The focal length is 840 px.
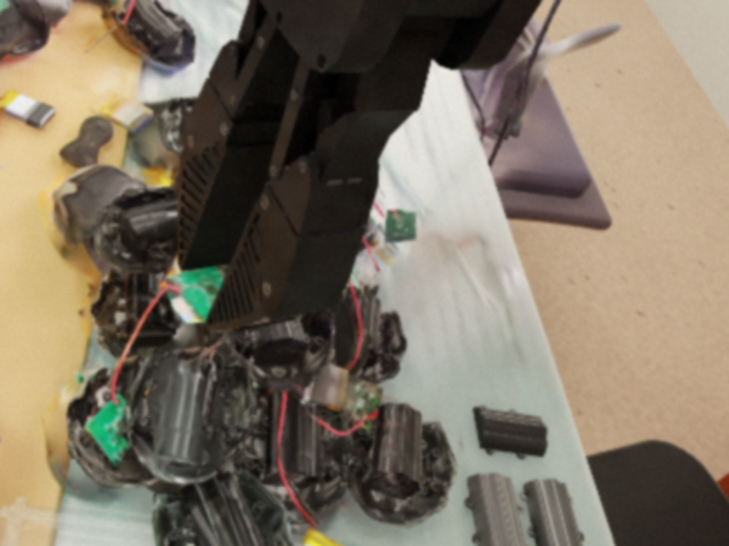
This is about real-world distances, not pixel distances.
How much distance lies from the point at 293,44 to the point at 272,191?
0.061m

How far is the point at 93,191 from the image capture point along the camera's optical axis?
427mm

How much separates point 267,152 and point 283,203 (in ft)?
0.145

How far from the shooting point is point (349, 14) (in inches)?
7.24

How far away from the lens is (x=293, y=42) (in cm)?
20.5

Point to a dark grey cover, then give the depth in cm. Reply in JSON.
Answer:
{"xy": [487, 515], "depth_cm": 41.3}

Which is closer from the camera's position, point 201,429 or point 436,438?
point 201,429

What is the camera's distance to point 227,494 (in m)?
0.354

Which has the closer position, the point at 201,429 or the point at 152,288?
the point at 201,429

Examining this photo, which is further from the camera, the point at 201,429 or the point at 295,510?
the point at 295,510

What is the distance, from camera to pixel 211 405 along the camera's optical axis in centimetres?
35.5

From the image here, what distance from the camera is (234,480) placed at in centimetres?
36.3

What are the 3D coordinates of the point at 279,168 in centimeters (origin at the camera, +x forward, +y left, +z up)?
(24.8, 2.5, 3.1)

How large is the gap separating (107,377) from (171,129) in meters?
0.171

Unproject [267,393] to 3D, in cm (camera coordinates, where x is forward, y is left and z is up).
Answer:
(40.8, 4.7, -5.7)

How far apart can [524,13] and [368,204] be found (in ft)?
0.247

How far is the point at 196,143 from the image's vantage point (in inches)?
11.64

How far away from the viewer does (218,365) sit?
1.204ft
